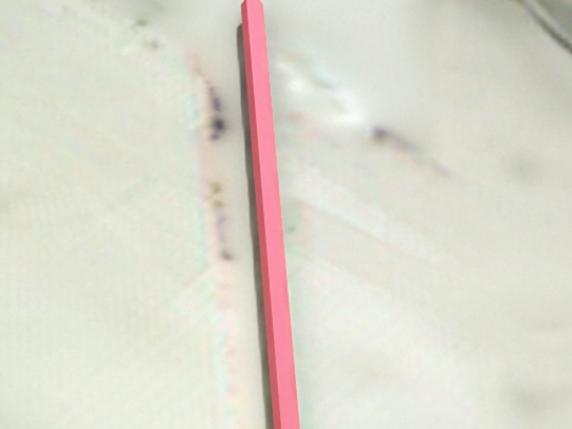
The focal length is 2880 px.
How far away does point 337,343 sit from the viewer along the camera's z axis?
526 millimetres

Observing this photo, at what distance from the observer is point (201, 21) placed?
58.4 centimetres

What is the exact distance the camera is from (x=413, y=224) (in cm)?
54.7

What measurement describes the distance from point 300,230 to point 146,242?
29 mm

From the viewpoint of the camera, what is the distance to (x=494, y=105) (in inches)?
22.41

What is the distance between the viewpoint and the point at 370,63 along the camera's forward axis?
0.576m

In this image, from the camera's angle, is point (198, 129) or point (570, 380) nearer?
point (570, 380)

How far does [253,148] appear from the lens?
1.819ft

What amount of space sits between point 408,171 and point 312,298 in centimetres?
3.8

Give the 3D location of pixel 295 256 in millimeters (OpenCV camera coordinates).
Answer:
(2, 8, 541)

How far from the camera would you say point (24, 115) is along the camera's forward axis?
0.564m

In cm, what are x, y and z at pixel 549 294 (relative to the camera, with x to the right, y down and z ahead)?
(4.9, 1.5, 53.5)

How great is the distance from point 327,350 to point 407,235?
0.108 feet

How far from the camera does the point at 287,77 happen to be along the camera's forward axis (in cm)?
57.3

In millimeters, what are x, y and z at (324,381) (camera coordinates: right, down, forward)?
(7, 30, 520)

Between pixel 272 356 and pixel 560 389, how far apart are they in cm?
5.2

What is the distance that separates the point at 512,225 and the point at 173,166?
0.217 feet

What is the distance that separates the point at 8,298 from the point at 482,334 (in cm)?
8.7

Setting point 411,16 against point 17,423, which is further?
point 411,16

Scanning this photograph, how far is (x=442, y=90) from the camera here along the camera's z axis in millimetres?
572
